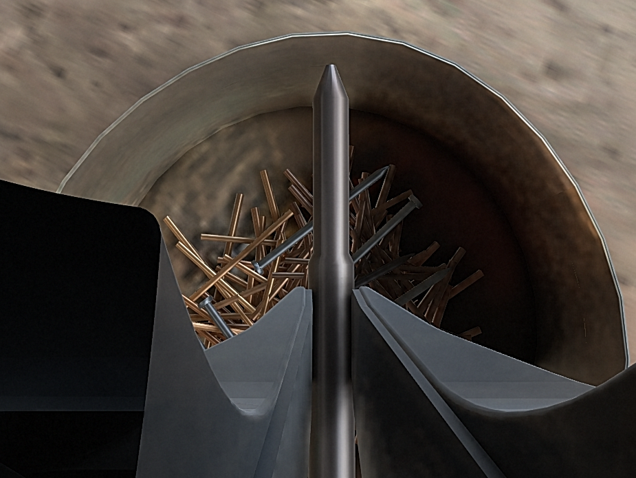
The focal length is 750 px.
Operator: left or right to line up w/ the nail near (272, 256)? Reply in plain English.
Robot: For alignment with the nail near (272, 256), the direction of travel is left.
Operator: How far to go forward till I'm level with the nail near (272, 256) in cm? Reply in plain English.
Robot: The gripper's remaining advance to be level with the nail near (272, 256) is 4.2 centimeters.
